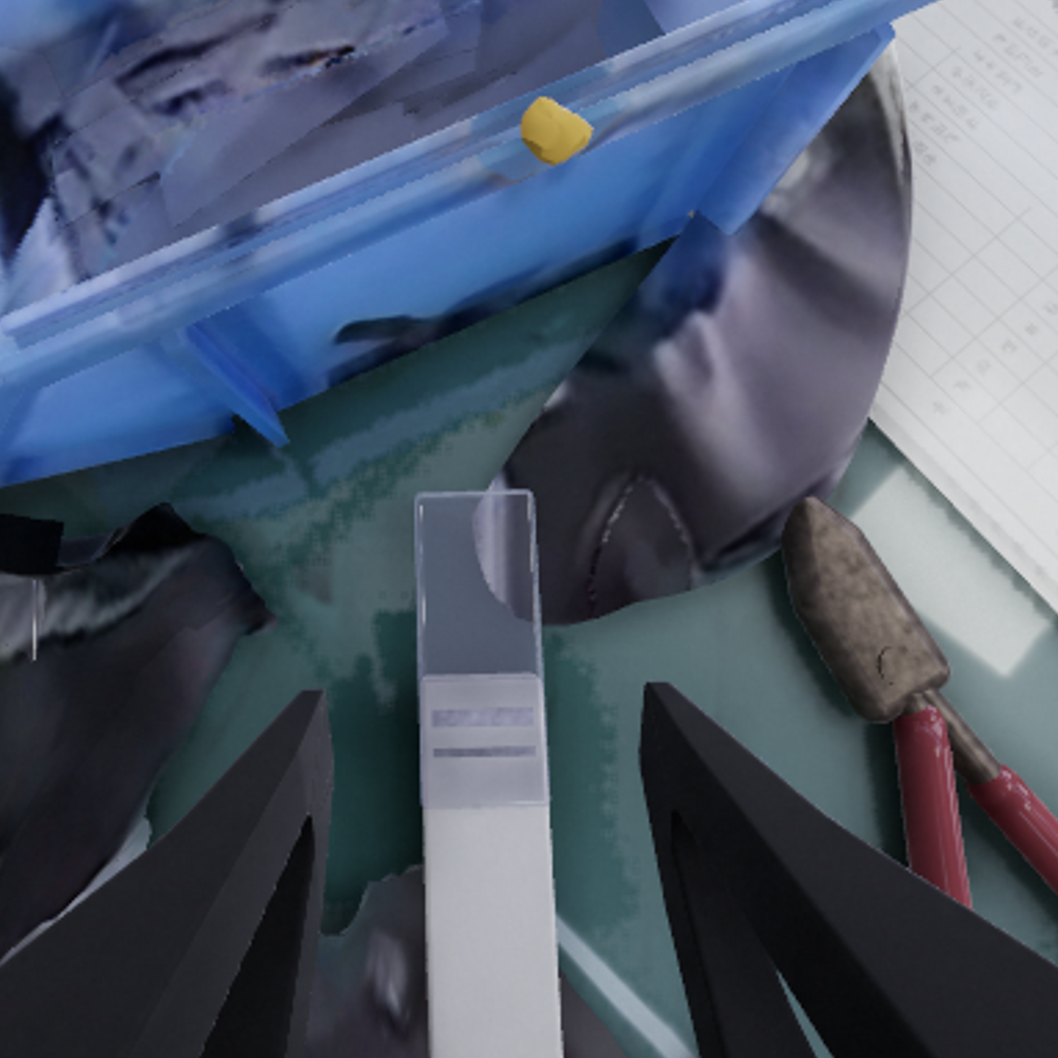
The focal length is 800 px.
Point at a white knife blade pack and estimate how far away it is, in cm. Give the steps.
Location: (465, 658)
Edge pixels: (420, 789), (549, 785)
Apparent size = sqrt((549 - 420)^2 + (789 - 785)^2) = 129 px
Actual size ≈ 2.2 cm
Distance from the camera = focal length * actual size / apparent size = 800 * 2.2 / 129 = 13.6 cm
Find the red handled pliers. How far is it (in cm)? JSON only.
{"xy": [907, 675], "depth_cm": 14.2}
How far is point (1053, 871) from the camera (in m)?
0.136
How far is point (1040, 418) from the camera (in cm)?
15.7
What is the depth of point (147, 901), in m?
0.059
